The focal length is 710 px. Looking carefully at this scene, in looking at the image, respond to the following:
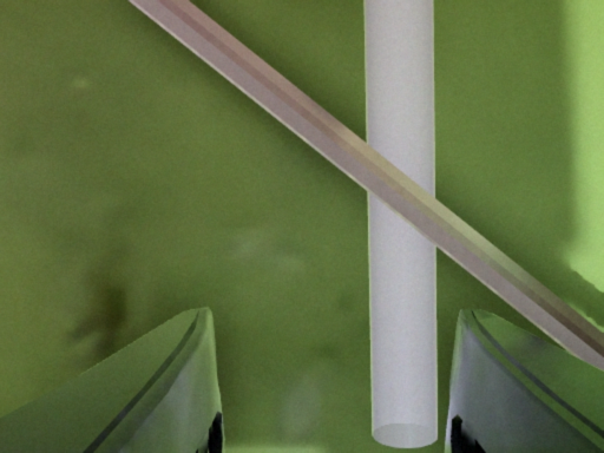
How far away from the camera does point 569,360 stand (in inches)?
2.38

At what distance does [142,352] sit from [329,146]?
0.086ft

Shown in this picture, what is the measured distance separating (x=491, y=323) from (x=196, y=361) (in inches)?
1.23

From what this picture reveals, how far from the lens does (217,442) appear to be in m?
0.073

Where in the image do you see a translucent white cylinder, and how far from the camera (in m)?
(404, 371), 0.076 m

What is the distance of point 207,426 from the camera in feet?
0.215

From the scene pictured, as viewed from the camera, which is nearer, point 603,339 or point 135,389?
point 135,389

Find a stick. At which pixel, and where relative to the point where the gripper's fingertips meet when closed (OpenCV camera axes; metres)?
(524, 290), offset (0.019, -0.009, -0.010)

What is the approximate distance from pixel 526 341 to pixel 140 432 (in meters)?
0.038

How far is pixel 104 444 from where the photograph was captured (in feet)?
0.133

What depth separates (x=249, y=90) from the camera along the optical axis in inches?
2.74

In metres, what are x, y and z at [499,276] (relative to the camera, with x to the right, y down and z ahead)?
(0.020, 0.005, 0.070)

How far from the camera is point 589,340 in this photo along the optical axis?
71 mm

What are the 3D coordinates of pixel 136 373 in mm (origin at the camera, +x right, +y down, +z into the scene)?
(-13, 11, 55)

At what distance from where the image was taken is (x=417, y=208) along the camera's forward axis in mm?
70

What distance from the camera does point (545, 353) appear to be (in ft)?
0.206

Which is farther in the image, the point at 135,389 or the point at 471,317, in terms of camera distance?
the point at 471,317
